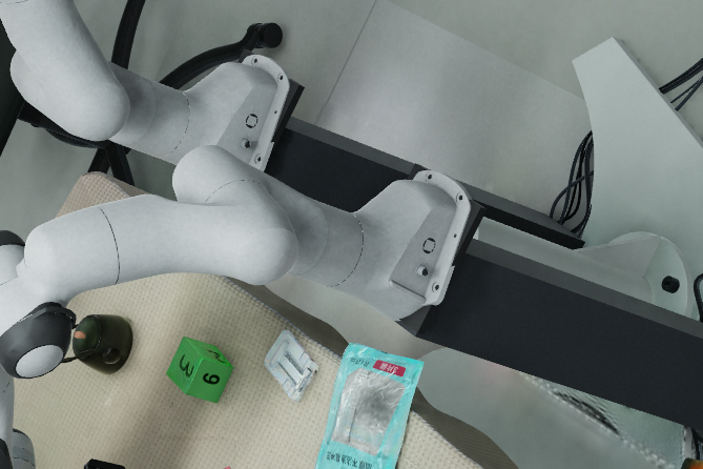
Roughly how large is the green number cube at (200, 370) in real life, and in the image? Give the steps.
True span ~ 9.1 cm
Endpoints: (173, 357), (226, 382)
Apparent span = sqrt((226 - 173)**2 + (382 - 357)**2) = 59 px
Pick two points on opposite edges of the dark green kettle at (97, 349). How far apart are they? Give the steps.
True span ~ 9.1 cm
Endpoints: (92, 368), (109, 314)
Apparent span = sqrt((109 - 92)**2 + (368 - 314)**2) = 57 px
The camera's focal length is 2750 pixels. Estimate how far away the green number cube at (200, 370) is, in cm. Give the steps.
Depth = focal length * true span / apparent span = 2750 * 9.1 / 59 = 424.2 cm
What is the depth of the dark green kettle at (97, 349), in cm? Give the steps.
Depth = focal length * true span / apparent span = 2750 * 9.1 / 57 = 439.0 cm
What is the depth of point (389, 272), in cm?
388.9
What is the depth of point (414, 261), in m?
3.91
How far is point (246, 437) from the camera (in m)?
4.17
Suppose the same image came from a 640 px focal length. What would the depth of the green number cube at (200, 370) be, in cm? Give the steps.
Depth = focal length * true span / apparent span = 640 * 9.1 / 59 = 98.7 cm
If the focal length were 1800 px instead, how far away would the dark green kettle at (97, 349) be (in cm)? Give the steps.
Depth = focal length * true span / apparent span = 1800 * 9.1 / 57 = 287.4 cm
